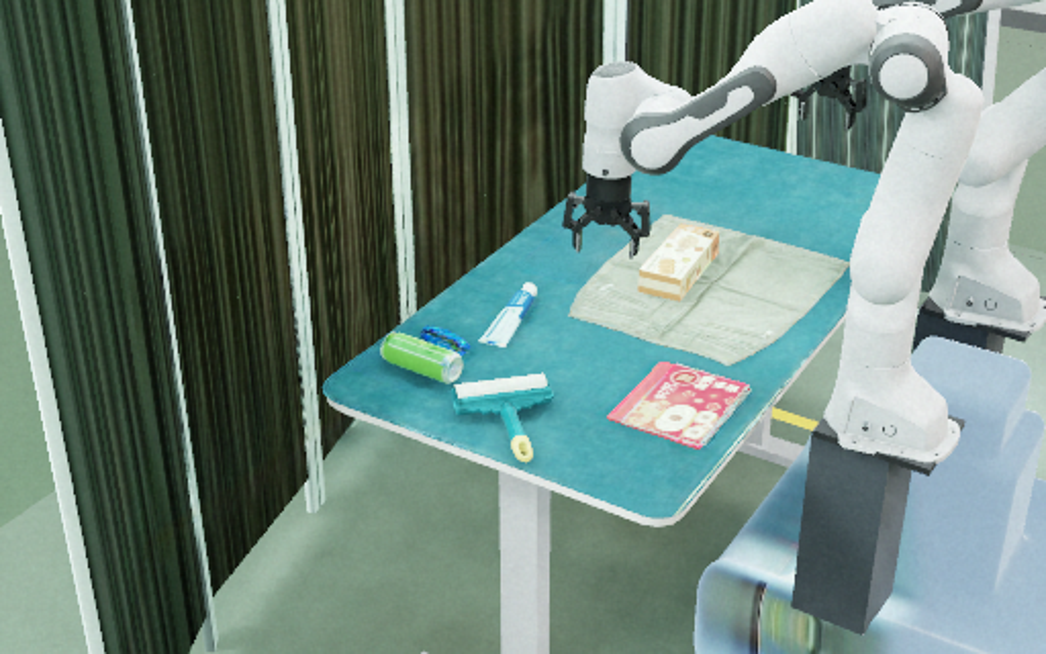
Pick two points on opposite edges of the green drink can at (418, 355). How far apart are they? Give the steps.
Physical size ≈ 15.5 cm
Opposite edges: (382, 343), (461, 371)
Size in pixels = √((461 - 382)² + (371 - 343)²) = 84 px
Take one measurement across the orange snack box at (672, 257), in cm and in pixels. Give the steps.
Physical size ≈ 9.9 cm
Opposite edges: (659, 246), (698, 277)
Size in pixels = √((698 - 659)² + (277 - 246)²) = 50 px
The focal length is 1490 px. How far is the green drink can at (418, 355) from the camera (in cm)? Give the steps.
Distance = focal length × physical size / size in pixels = 1490 × 15.5 / 84 = 274.9 cm
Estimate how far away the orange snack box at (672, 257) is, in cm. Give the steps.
Distance = focal length × physical size / size in pixels = 1490 × 9.9 / 50 = 295.0 cm
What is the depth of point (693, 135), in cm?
226.9
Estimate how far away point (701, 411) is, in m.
2.57
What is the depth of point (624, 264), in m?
3.04
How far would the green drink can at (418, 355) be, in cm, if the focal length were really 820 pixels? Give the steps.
Distance = focal length × physical size / size in pixels = 820 × 15.5 / 84 = 151.3 cm
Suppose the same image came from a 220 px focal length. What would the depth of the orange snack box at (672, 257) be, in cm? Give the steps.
Distance = focal length × physical size / size in pixels = 220 × 9.9 / 50 = 43.6 cm
